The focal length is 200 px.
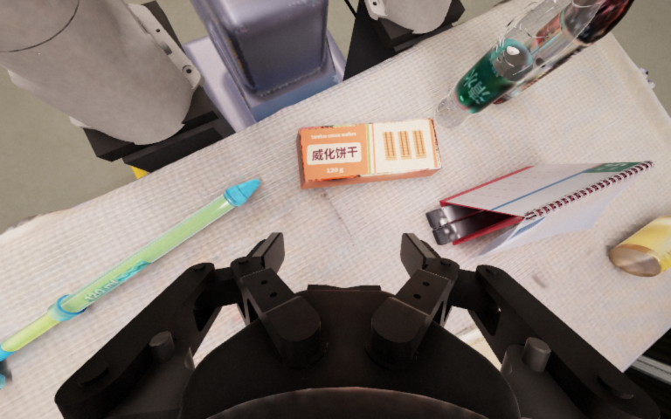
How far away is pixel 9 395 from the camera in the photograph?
0.260 m

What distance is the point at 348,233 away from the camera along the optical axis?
0.332 metres

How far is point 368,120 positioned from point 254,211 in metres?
0.249

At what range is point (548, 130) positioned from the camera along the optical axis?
39.8 cm

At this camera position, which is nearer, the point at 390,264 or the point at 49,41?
the point at 49,41

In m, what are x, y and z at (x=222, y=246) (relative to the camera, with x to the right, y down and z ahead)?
(-0.173, 0.057, 0.308)

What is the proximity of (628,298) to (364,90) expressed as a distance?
0.630 meters

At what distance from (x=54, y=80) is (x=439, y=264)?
36.7 cm

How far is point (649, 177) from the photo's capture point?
16.32 inches

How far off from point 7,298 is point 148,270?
0.173 metres

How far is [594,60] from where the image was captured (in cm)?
43.0

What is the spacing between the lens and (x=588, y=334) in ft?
1.187

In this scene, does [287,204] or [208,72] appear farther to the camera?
[208,72]

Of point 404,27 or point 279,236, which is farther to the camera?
point 404,27

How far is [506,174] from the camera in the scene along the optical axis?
14.85 inches

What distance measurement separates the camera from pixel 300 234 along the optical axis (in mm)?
323

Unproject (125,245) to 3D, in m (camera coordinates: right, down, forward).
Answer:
(-0.306, 0.053, 0.293)
